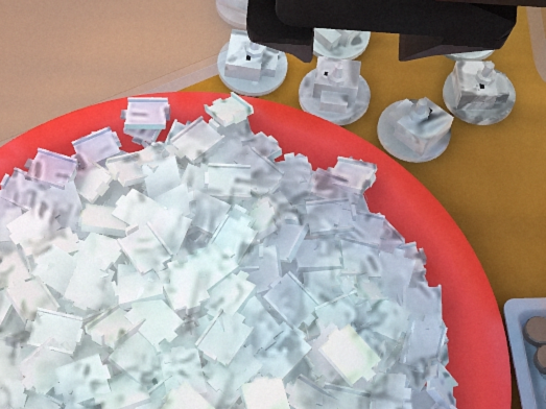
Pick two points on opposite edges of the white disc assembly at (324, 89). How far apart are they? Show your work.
Real span ≈ 3.2 cm
Edges: (299, 86), (370, 95)
Span in pixels = √((370 - 299)² + (95 - 86)²) = 72 px
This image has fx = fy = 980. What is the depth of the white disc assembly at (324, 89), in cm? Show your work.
Depth = focal length · real span / span in pixels = 980 · 3.2 / 72 = 43.6 cm
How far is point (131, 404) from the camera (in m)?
0.340
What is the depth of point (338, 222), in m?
0.386
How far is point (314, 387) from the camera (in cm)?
35.0
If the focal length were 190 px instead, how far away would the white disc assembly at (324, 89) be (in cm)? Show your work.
Depth = focal length · real span / span in pixels = 190 · 3.2 / 72 = 8.4 cm
